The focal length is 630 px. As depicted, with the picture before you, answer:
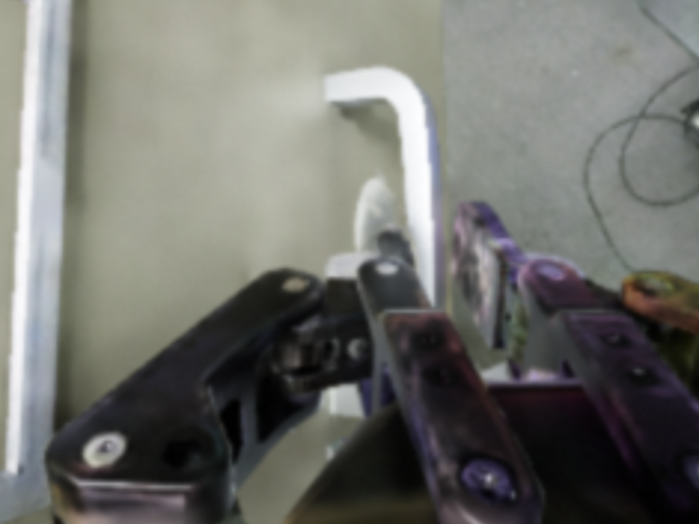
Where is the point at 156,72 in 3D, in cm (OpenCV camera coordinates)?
(-4.0, -3.9, 12.2)

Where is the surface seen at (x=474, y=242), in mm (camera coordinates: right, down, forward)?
(30, -6, 157)

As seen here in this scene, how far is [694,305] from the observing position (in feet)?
0.390

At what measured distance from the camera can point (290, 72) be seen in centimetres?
16.4

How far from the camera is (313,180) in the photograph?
17.3cm

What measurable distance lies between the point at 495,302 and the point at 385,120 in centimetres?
9.2

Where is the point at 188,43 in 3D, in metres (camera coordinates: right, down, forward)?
(-0.035, -0.048, 0.130)

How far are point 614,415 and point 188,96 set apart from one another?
98 mm

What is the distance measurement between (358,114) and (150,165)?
0.297 ft

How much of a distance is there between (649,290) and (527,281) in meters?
0.022

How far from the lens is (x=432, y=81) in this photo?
0.252 metres

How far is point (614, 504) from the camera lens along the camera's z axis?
0.081 metres

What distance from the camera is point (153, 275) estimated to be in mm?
123

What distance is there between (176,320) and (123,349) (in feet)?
0.046

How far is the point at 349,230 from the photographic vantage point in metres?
0.190

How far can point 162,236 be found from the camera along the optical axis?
0.408 feet

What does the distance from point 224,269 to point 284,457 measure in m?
0.050

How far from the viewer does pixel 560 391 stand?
0.330 ft
